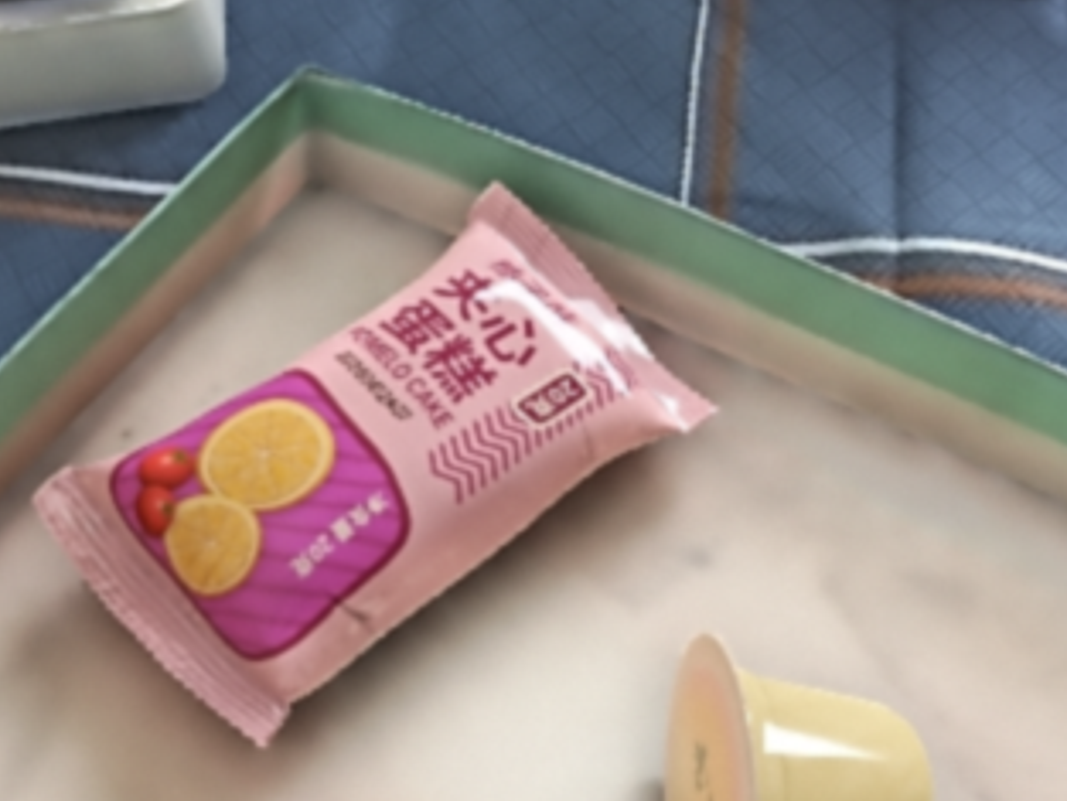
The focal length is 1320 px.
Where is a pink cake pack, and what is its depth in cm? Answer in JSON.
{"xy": [339, 550], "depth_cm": 22.0}
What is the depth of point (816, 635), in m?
0.24
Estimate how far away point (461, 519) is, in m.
0.23
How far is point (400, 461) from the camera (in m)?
0.23
